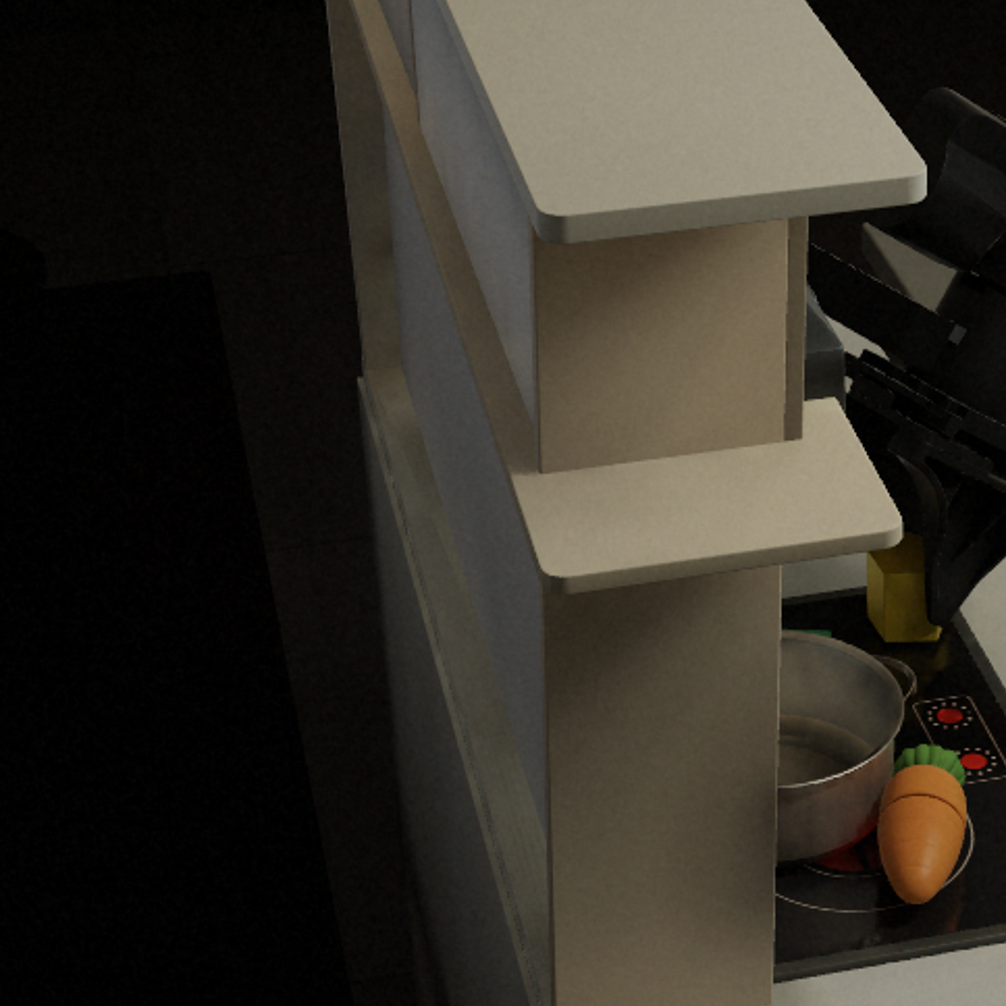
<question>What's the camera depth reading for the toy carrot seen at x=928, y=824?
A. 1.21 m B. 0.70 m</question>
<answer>A</answer>
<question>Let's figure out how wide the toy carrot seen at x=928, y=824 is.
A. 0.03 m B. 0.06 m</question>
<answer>A</answer>
